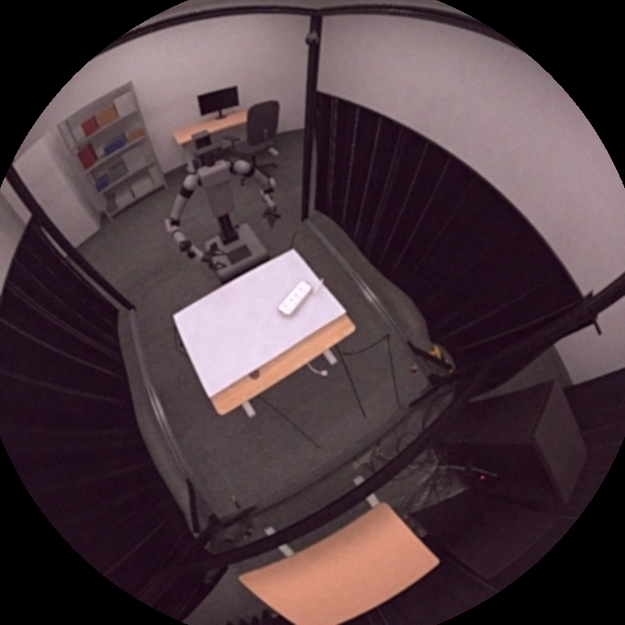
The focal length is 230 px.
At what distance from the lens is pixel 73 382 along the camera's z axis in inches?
31.37

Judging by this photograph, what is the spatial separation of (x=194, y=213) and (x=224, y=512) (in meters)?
3.03

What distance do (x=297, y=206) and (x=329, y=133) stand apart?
1.07m

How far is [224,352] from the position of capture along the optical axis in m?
1.06

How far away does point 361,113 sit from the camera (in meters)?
1.02

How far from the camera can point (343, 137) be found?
1.36 m

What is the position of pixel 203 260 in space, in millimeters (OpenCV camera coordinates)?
(-580, -280, 1123)

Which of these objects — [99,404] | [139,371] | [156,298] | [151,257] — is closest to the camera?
[99,404]

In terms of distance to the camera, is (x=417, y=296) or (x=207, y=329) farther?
(x=417, y=296)

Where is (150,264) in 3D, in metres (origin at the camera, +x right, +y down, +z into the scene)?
(-1.750, -0.513, 2.037)

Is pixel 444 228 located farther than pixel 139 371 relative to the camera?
No

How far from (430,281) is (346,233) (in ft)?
3.45

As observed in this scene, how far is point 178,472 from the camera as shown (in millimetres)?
1260

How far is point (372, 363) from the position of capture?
174.0 centimetres

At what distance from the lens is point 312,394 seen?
161.7 cm

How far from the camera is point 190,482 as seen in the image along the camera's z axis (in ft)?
3.88

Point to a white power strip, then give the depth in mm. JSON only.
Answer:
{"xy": [289, 308], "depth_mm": 1148}

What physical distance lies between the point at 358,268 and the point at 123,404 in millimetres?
2348
